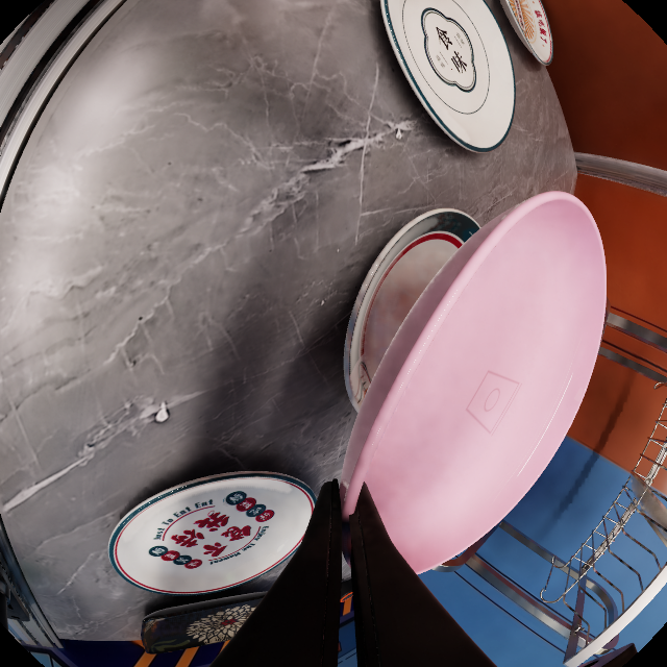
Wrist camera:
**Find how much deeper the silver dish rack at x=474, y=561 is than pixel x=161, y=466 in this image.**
Around 82 mm, I think.

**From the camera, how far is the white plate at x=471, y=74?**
It's roughly 192 mm from the lens.

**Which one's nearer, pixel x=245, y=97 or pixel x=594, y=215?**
Looks like pixel x=245, y=97.

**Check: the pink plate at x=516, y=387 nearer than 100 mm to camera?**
nope

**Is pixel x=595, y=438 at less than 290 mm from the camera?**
nope

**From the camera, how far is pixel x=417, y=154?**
Its depth is about 202 mm.

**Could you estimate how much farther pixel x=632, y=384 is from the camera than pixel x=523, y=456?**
About 199 mm.

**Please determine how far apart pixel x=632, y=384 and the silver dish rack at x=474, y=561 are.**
The distance is about 455 mm.

